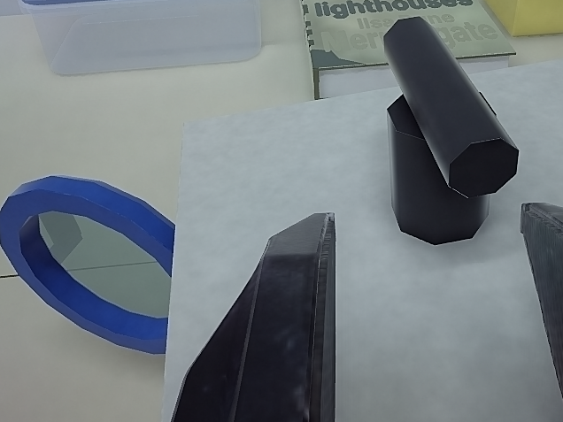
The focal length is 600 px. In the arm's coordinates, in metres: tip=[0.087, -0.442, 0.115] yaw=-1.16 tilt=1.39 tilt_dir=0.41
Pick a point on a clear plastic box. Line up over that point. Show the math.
Clear plastic box: at (235, 19)
Going straight down, the gripper lands at: (419, 322)
Offset right in the picture ≈ -0.117 m
Offset up in the picture ≈ 0.407 m
Picture right, in the arm's axes = (cos(yaw), sin(yaw)) = (cos(-1.16), sin(-1.16)) = (0.399, -0.917)
Picture up, in the arm's axes = (-sin(yaw), cos(yaw)) = (0.917, 0.399)
Move = offset right × picture right + offset up × picture up = -0.117 × (0.399, -0.917) + 0.407 × (0.917, 0.399) = (0.327, 0.270) m
New position = tip + move = (0.087, -0.442) + (0.327, 0.270) = (0.414, -0.172) m
Length of the move = √(0.327² + 0.270²) = 0.424 m
Lined up before the move (within 0.02 m)? 0.424 ≥ 0.02, so no
